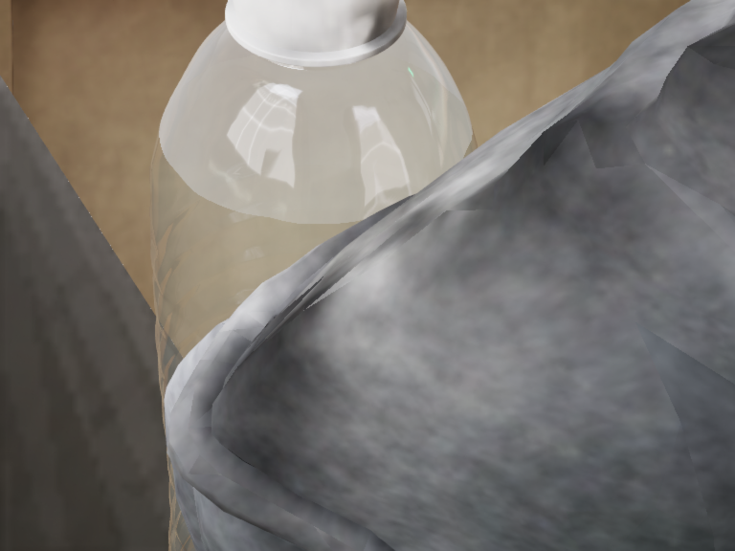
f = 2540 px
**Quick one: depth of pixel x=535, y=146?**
About 11.5 in

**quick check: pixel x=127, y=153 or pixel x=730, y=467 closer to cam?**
Pixel x=730, y=467

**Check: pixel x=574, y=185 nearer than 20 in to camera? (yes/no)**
Yes

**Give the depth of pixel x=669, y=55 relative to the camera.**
About 11.4 in

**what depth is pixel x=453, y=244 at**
About 11.8 in

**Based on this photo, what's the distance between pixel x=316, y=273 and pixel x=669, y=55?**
About 2.5 in

